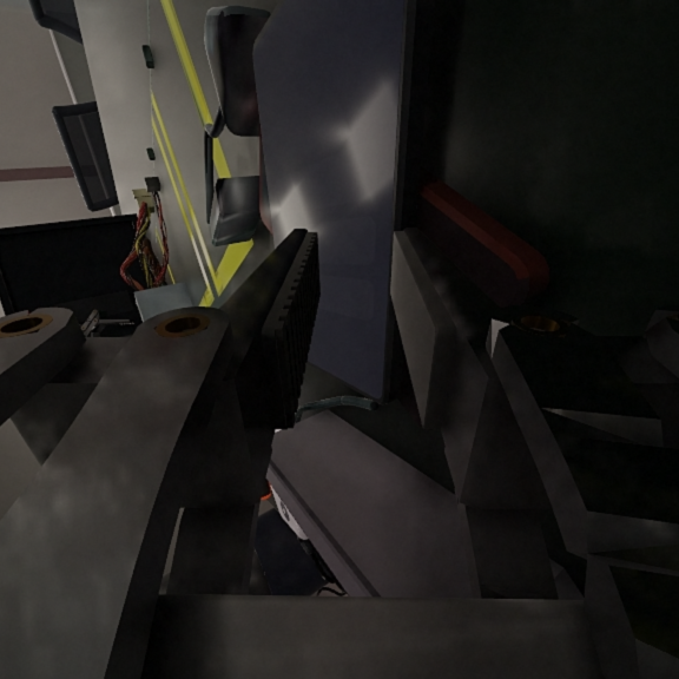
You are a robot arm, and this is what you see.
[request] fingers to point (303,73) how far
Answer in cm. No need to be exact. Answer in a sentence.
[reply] Measured from the fingertips, point (303,73) is 7 centimetres away.
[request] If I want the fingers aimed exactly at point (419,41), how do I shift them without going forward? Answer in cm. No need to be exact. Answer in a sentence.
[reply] Aiming the tool tip at point (419,41) without moving forward requires 1 centimetre to the right and 5 centimetres up.
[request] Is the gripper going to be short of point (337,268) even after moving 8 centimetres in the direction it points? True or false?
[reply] False
